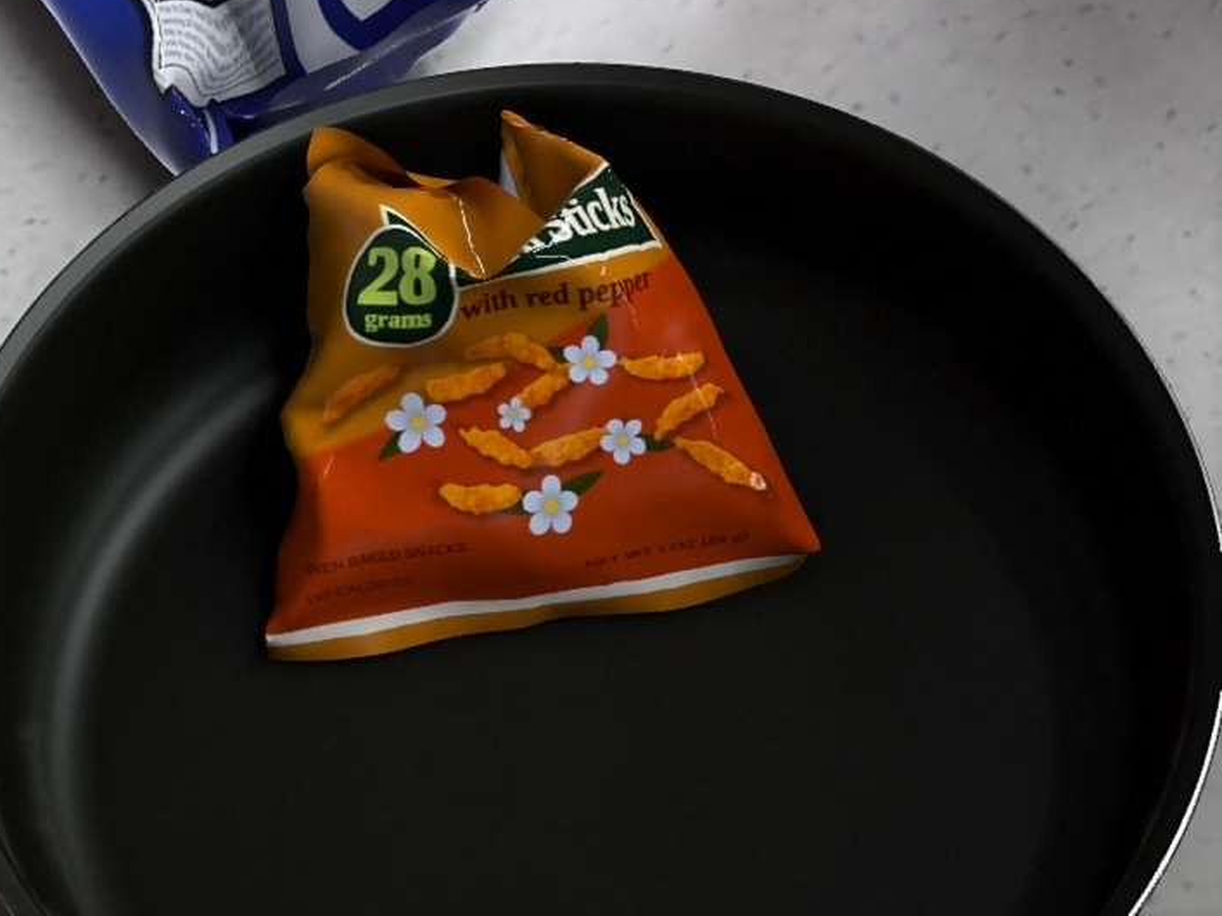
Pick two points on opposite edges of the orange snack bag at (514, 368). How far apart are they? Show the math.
Real span ≈ 9.8 cm
Opposite edges: (491, 181), (546, 620)
Span in pixels = √((546 - 491)² + (620 - 181)²) = 442 px
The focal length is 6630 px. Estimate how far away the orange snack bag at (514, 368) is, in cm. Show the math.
Distance = focal length × real span / span in pixels = 6630 × 9.8 / 442 = 147.0 cm
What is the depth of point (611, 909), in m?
1.43
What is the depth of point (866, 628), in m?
1.47
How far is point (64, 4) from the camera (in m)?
1.53
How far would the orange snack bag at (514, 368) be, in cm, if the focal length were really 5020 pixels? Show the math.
Distance = focal length × real span / span in pixels = 5020 × 9.8 / 442 = 111.3 cm
